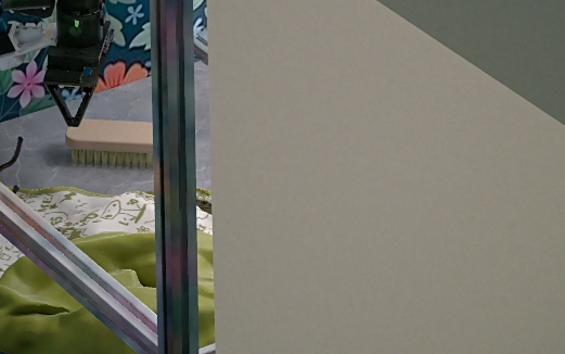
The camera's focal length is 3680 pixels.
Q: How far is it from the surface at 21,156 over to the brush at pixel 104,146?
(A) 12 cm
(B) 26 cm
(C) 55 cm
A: A
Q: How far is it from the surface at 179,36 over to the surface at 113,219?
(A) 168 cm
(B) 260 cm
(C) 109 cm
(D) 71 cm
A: C
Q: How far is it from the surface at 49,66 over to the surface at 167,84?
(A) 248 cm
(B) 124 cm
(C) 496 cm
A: B
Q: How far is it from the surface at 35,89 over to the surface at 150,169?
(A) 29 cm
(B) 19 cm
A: A
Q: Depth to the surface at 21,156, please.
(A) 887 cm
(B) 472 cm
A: B
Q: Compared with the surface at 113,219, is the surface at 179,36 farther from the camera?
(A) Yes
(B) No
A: B
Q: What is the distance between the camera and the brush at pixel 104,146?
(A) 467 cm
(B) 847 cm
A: A
